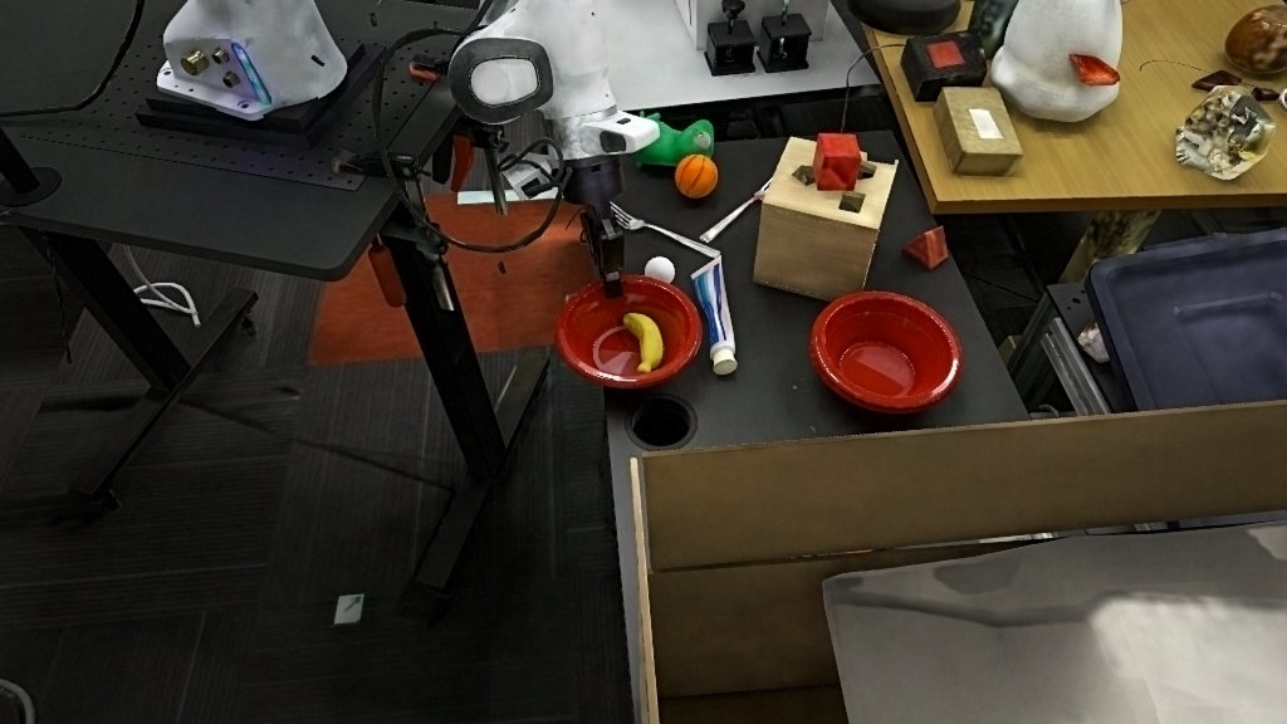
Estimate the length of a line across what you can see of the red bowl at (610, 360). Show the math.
Physical size ≈ 17.6 cm
Edges: (554, 331), (702, 331)
Size in pixels = 702 − 554 = 148 px
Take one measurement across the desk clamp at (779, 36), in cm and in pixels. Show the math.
Physical size ≈ 9.4 cm
Edges: (760, 35), (809, 39)
Size in pixels = √((809 − 760)² + (39 − 35)²) = 49 px
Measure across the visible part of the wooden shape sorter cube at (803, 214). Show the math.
Physical size ≈ 14.3 cm
Edges: (761, 204), (878, 234)
Size in pixels = √((878 − 761)² + (234 − 204)²) = 121 px
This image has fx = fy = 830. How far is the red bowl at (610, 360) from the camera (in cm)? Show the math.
Depth = focal length × physical size / size in pixels = 830 × 17.6 / 148 = 98.7 cm
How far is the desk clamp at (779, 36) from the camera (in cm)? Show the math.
Depth = focal length × physical size / size in pixels = 830 × 9.4 / 49 = 159.2 cm
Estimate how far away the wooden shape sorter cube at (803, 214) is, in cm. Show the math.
Depth = focal length × physical size / size in pixels = 830 × 14.3 / 121 = 98.1 cm
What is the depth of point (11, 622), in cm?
157.6
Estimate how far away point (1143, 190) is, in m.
1.187
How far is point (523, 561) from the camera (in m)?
1.647
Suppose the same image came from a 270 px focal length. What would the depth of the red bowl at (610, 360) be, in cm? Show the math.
Depth = focal length × physical size / size in pixels = 270 × 17.6 / 148 = 32.1 cm
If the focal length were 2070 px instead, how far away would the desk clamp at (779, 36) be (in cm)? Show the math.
Depth = focal length × physical size / size in pixels = 2070 × 9.4 / 49 = 397.1 cm
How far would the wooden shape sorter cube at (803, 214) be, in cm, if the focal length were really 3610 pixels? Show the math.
Depth = focal length × physical size / size in pixels = 3610 × 14.3 / 121 = 426.6 cm
